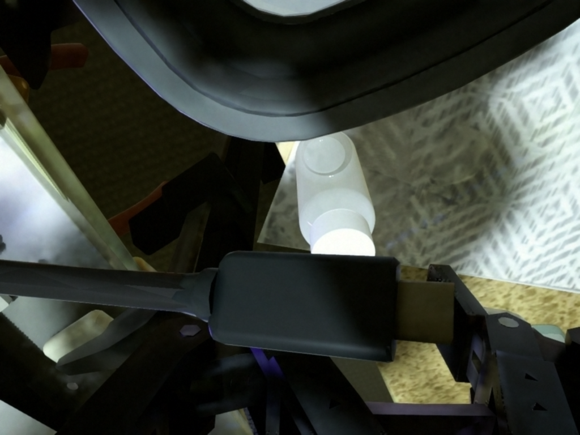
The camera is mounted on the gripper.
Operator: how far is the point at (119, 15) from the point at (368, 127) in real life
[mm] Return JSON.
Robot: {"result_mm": 156}
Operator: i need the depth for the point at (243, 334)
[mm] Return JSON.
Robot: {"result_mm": 71}
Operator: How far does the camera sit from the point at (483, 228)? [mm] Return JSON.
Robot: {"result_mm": 302}
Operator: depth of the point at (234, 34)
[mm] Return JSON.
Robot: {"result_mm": 151}
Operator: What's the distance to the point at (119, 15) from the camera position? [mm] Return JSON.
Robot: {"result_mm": 135}
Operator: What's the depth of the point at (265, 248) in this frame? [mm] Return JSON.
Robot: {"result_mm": 1383}
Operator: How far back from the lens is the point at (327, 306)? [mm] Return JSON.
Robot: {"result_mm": 68}
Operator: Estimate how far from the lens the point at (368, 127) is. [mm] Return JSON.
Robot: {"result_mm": 263}
